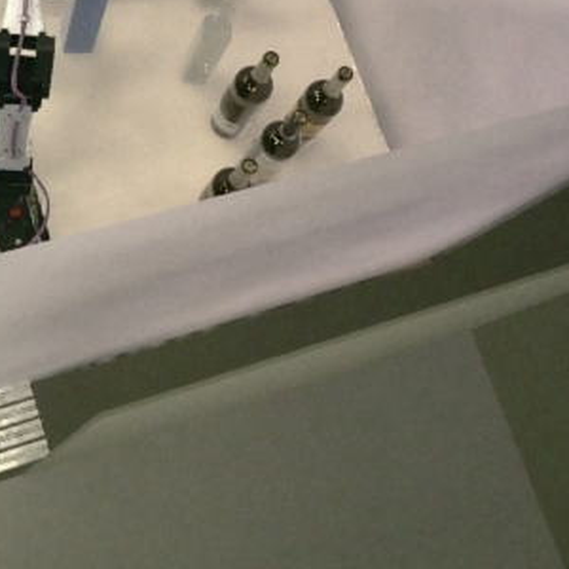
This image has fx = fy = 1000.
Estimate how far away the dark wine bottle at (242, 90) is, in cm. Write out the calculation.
Actual span ≈ 7.2 cm
Edge pixels: (231, 82), (263, 106)
Span in the image = √((263 − 231)² + (106 − 82)²) = 40 px
Depth = focal length × actual span ÷ span in the image = 1000 × 7.2 ÷ 40 = 180.0 cm
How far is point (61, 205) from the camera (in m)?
1.831
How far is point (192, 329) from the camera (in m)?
1.823
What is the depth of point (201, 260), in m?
1.184
